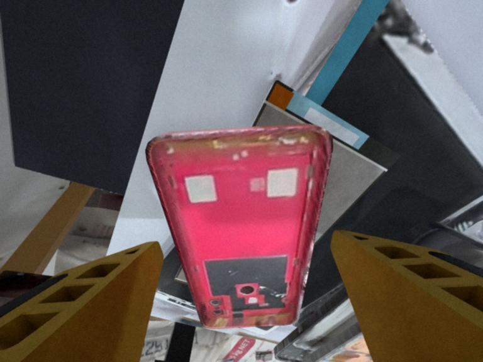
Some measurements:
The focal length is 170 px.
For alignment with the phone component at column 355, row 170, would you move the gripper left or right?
Pretty sure it's right.
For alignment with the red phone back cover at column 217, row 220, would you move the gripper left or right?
Pretty sure it's left.
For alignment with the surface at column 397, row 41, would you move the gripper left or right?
Pretty sure it's right.
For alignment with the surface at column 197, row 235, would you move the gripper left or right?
Pretty sure it's left.
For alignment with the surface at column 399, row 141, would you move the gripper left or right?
Pretty sure it's right.
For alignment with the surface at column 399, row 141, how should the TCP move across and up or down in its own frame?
Move 7.1 cm right and 5.3 cm up.
